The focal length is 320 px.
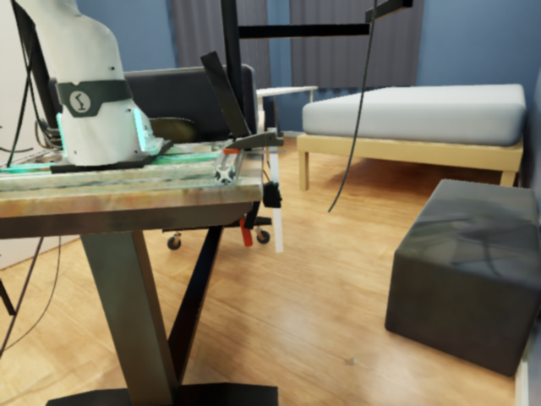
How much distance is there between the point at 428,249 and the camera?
3.443ft

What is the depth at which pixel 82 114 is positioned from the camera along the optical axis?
21.75 inches

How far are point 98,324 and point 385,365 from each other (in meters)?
1.109

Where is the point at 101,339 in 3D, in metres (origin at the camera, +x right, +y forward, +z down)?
(-0.645, 1.230, 0.522)

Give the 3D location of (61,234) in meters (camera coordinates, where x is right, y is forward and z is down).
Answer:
(-0.392, 0.603, 0.059)

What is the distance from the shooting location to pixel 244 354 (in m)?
1.125

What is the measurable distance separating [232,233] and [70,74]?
1.534 metres

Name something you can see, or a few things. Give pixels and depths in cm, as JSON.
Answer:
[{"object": "dark rectangular box", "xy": [466, 264], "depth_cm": 96.2}]

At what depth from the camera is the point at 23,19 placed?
0.781 meters

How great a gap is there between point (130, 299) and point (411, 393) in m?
0.849

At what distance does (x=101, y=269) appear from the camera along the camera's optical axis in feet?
2.118

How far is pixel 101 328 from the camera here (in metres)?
1.286

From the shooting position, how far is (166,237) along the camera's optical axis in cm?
200.9

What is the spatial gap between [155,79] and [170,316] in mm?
936

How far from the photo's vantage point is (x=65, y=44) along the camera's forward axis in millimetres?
517

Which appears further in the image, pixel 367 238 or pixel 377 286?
pixel 367 238

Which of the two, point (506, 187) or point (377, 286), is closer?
point (377, 286)

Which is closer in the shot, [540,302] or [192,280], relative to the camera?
[540,302]
